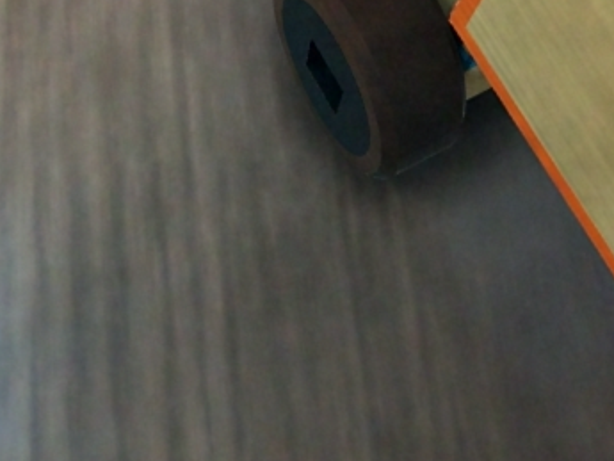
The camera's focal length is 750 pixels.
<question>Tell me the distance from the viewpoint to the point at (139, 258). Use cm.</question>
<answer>17.7 centimetres</answer>
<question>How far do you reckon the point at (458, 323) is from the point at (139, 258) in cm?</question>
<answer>7.7 centimetres</answer>
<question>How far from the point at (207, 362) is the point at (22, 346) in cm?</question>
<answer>4.2 centimetres</answer>
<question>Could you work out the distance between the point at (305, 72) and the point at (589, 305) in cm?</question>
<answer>8.8 centimetres</answer>
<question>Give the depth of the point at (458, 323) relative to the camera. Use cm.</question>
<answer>18.0 centimetres</answer>
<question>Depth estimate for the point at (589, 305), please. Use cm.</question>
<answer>18.3 centimetres</answer>
